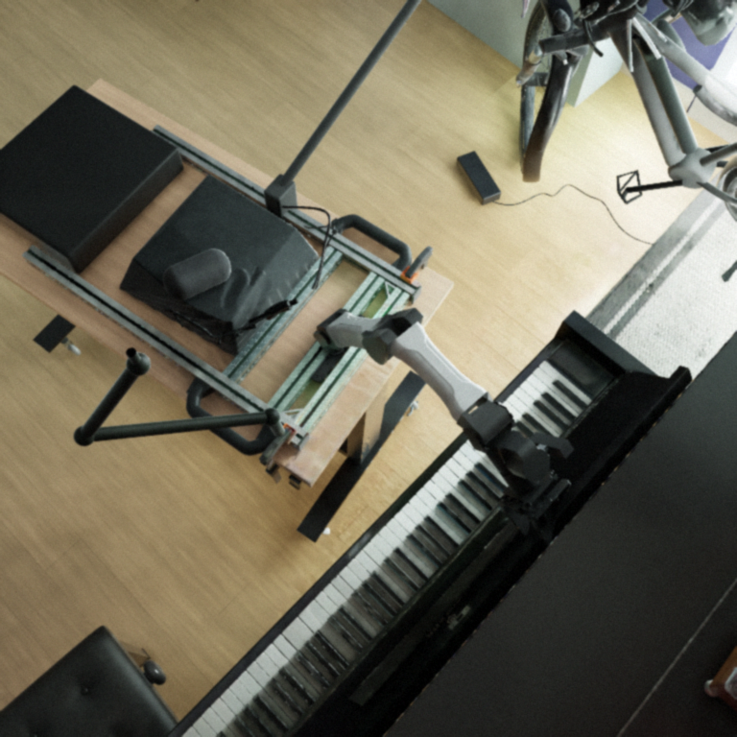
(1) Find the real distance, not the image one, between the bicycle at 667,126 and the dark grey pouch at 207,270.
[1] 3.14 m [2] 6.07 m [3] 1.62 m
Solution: [3] 1.62 m
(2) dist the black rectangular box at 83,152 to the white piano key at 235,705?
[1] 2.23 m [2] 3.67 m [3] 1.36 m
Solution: [3] 1.36 m
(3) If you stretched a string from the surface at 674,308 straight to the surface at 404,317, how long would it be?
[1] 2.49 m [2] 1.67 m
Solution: [2] 1.67 m
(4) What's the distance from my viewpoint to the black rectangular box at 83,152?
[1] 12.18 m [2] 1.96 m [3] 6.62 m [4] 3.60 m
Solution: [2] 1.96 m
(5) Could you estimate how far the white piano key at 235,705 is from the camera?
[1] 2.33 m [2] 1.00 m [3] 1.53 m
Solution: [3] 1.53 m
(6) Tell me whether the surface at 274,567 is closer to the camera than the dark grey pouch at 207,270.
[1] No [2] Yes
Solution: [1] No
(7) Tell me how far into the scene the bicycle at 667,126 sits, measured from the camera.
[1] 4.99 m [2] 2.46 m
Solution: [2] 2.46 m
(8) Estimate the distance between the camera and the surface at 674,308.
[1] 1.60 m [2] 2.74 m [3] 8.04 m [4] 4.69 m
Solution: [2] 2.74 m
